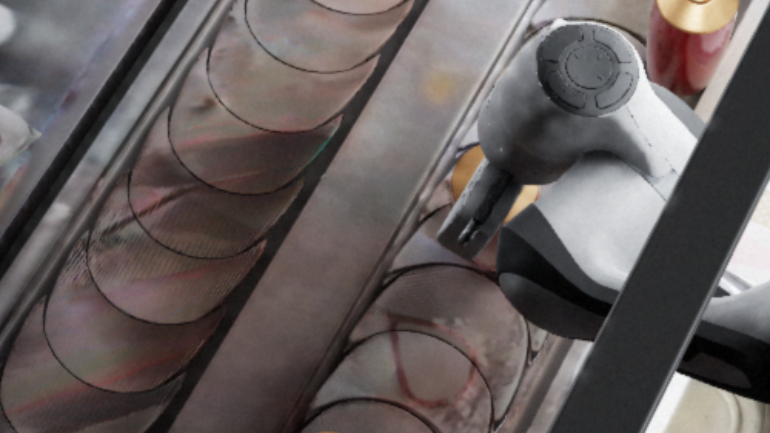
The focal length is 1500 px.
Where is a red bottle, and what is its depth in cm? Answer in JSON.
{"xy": [684, 40], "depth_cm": 140.1}
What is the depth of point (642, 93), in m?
1.010
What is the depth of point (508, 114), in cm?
105.8
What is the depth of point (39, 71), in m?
1.598
